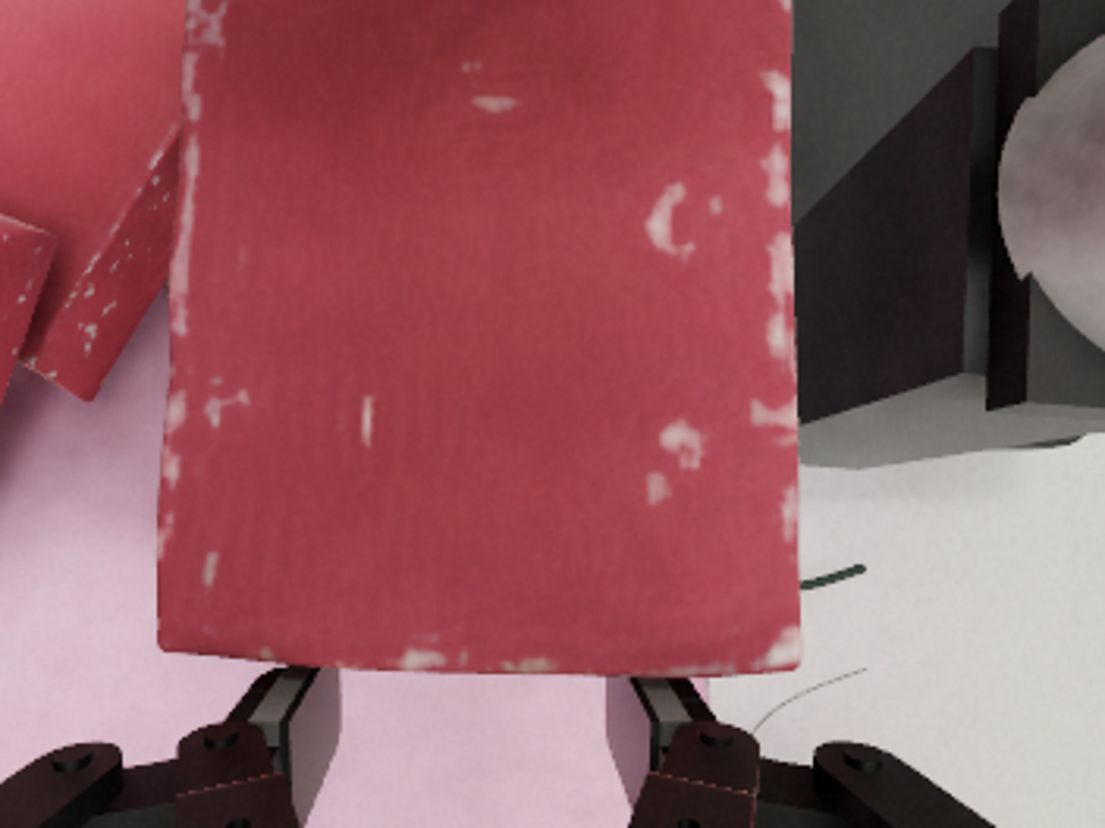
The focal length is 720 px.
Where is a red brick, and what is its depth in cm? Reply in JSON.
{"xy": [510, 293], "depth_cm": 12.9}
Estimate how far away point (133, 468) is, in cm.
29.3
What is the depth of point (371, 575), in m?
0.125
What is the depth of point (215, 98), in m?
0.132
